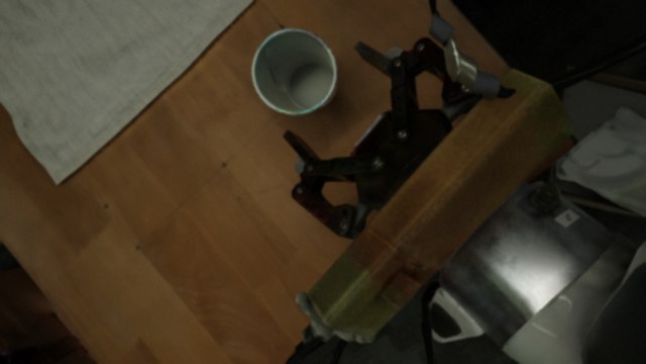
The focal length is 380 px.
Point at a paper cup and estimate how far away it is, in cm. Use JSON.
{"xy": [280, 61], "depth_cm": 37.4}
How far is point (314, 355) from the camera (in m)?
1.34
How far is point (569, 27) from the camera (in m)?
1.14
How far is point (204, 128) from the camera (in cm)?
44.7
